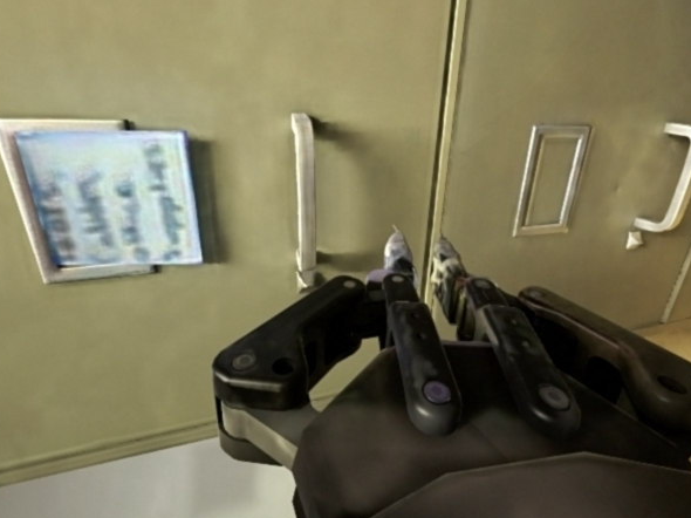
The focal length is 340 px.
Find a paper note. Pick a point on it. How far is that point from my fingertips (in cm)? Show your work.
Where the fingertips would meet: at (416, 239), depth: about 18.5 cm
Paper note: at (98, 196), depth: about 17.9 cm
Ahead = object depth - fingertip depth = 17.9 - 18.5 = -0.6 cm
Right of the fingertips: about -17.0 cm
Down from the fingertips: about -2.3 cm
Distance = sqrt(ahead^2 + right^2 + down^2) = sqrt((-0.6)^2 + (-17.0)^2 + (-2.3)^2) = 17.2 cm
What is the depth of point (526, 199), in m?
0.27
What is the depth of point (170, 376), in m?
0.23
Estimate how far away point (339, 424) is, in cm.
7.1
